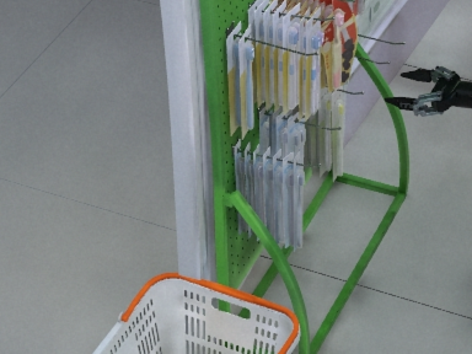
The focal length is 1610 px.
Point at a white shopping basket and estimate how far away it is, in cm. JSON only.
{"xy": [231, 330], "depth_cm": 329.1}
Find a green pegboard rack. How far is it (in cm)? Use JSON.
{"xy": [278, 263], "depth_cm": 322.8}
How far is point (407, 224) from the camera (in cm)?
374.2
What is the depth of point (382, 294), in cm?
356.4
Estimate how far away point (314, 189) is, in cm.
385.3
